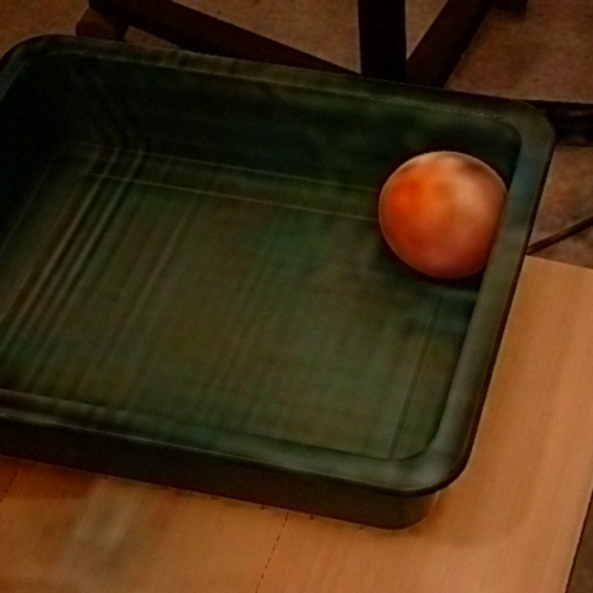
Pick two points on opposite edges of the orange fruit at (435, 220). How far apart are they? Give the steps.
Actual size ≈ 7.0 cm
Edges: (421, 271), (456, 151)
Size in the image = √((456 − 421)² + (271 − 151)²) = 125 px
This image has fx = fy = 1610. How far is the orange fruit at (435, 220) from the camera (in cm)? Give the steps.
Depth = focal length × actual size ÷ size in the image = 1610 × 7.0 ÷ 125 = 90.2 cm
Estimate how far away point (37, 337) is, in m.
0.919
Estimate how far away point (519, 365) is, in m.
0.891
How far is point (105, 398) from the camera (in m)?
0.887
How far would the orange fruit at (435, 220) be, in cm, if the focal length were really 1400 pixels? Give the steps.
Depth = focal length × actual size ÷ size in the image = 1400 × 7.0 ÷ 125 = 78.4 cm
